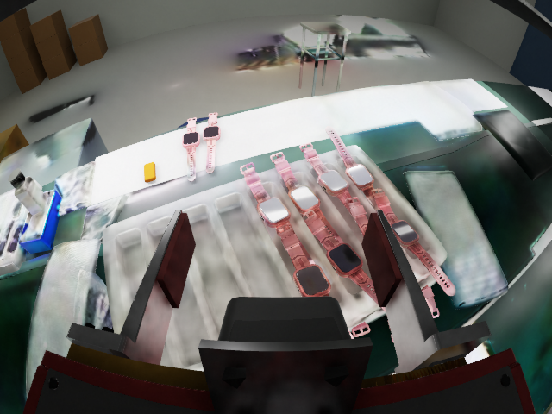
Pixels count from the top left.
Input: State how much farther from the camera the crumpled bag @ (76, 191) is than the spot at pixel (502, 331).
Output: About 178 mm
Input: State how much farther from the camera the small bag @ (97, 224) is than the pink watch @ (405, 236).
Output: About 64 mm
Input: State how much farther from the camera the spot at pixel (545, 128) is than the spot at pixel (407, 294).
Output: About 765 mm
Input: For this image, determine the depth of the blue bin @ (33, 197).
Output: About 420 mm
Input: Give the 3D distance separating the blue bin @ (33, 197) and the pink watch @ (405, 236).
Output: About 754 mm
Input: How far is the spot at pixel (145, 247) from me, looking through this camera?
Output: About 386 mm
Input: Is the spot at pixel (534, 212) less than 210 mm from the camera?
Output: No
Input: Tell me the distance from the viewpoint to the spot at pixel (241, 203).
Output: About 459 mm
